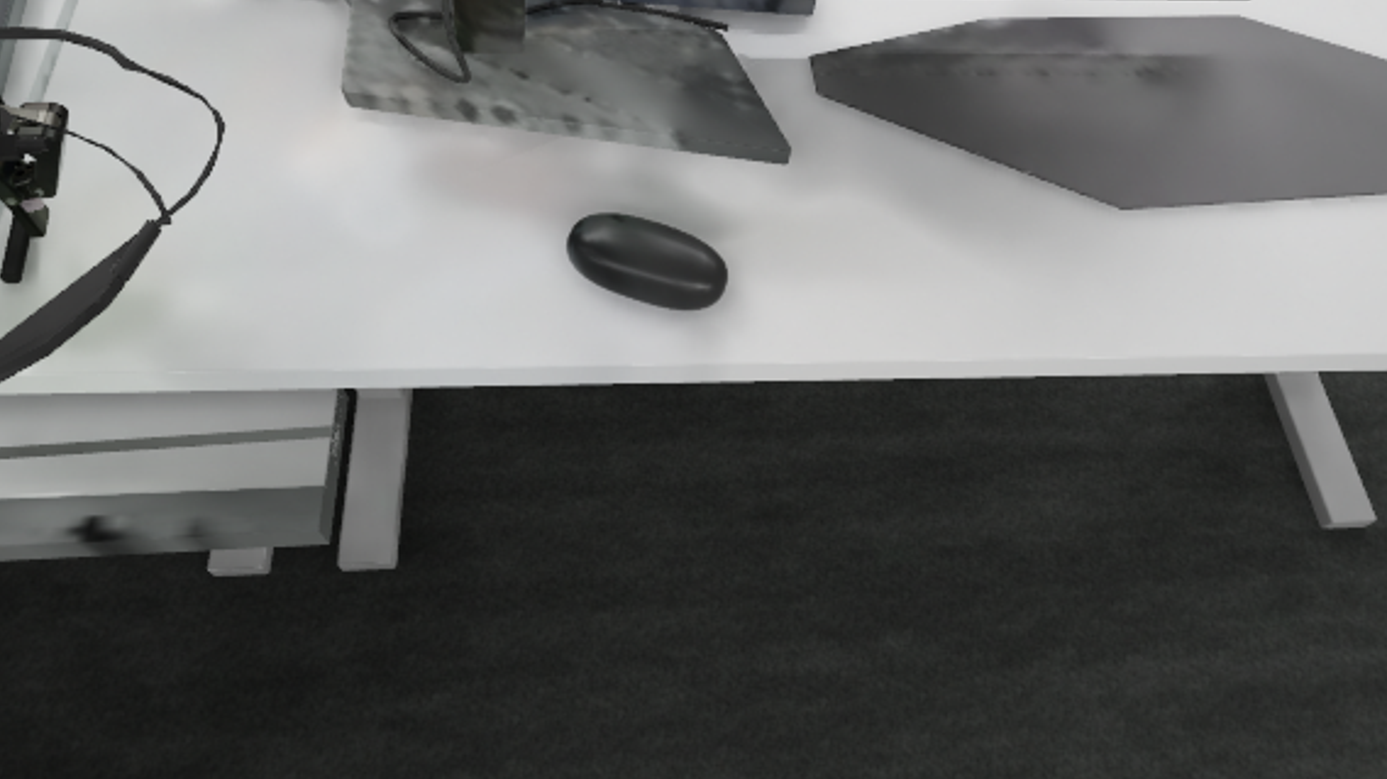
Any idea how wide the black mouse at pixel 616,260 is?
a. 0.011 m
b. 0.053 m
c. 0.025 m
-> b. 0.053 m
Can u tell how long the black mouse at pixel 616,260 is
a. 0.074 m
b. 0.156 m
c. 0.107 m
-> c. 0.107 m
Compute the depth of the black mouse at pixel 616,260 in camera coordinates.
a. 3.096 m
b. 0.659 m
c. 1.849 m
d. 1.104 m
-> b. 0.659 m
